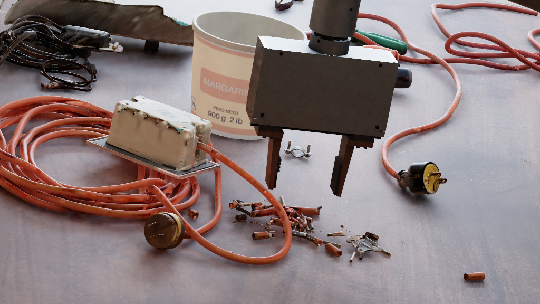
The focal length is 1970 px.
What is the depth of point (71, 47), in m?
2.413
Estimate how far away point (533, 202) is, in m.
2.255
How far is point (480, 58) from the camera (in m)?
2.762
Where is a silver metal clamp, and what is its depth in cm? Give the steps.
Pixel: (308, 154)
Opposite edges: (286, 147), (310, 152)
Size in pixels = sqrt((310 - 286)**2 + (152 - 147)**2) = 25 px
Actual size ~ 2.8 cm
Distance from the camera = focal length * actual size / size in pixels = 1970 * 2.8 / 25 = 220.6 cm
